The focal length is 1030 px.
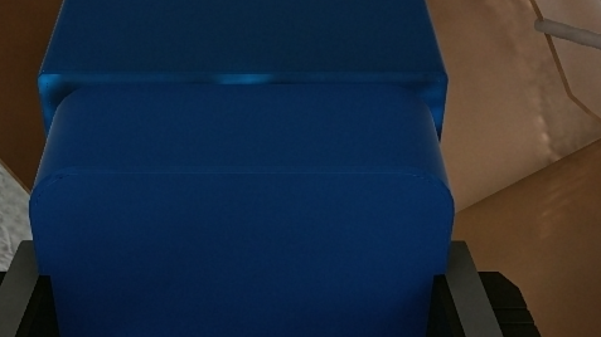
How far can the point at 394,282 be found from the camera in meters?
0.152

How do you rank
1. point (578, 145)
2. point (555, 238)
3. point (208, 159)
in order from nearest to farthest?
point (208, 159), point (555, 238), point (578, 145)

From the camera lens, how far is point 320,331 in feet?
0.518

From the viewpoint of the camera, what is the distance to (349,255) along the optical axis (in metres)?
0.149

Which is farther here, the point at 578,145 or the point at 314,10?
the point at 578,145

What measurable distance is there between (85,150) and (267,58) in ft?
0.112

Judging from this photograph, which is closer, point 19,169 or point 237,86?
point 237,86

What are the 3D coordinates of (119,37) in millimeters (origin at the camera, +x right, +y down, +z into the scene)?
(-29, -21, 164)

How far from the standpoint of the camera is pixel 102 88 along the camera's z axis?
154mm

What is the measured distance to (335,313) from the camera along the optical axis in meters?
0.156

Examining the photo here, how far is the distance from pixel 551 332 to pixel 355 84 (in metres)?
0.298

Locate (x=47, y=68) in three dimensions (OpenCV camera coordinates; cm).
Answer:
(-3.9, -1.5, 15.6)

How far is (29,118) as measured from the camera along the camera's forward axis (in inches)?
10.52

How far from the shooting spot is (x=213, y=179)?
0.459 feet

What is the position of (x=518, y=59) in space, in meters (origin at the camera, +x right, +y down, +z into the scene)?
(0.108, -0.054, 0.515)

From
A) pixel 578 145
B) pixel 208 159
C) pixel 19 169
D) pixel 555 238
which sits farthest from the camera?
pixel 578 145

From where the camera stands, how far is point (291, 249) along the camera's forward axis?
0.486 feet

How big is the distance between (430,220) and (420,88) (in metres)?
0.023

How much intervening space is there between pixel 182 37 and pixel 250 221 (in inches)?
1.46

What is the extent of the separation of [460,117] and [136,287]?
39.7cm

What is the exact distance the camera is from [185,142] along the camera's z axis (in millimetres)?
143

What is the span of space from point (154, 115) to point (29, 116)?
0.129 metres
